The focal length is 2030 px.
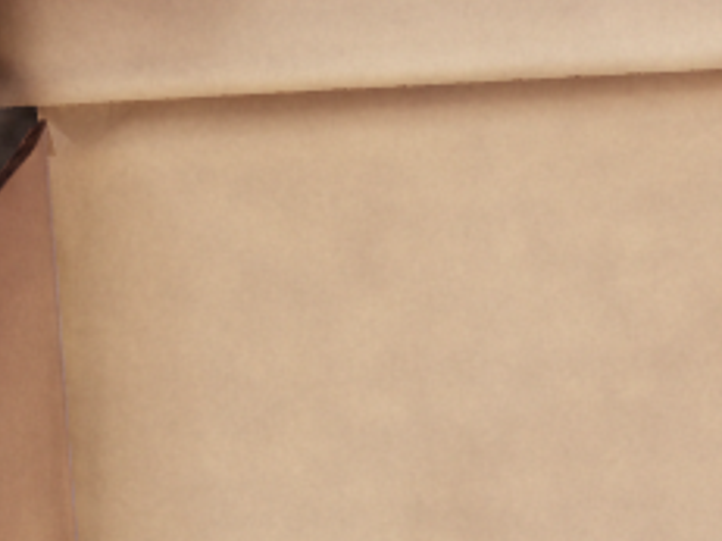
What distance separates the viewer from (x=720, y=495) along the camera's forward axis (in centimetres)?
15.2

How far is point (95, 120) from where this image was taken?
0.481 feet

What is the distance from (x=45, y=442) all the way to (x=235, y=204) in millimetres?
22

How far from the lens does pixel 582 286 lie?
0.489 feet

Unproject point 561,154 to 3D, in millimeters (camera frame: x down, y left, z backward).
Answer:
(-8, -14, -147)

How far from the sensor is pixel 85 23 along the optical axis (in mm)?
143

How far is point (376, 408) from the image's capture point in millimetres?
150

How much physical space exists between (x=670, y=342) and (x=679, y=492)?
0.037ft

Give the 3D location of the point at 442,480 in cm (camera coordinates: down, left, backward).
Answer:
(1.6, -0.6, -15.1)

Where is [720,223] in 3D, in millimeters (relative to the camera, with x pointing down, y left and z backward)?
(-3, -26, -148)

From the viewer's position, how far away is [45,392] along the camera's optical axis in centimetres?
14.3

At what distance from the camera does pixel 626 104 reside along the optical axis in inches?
5.78

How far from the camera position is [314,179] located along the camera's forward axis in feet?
0.483

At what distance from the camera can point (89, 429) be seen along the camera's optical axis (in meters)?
0.150
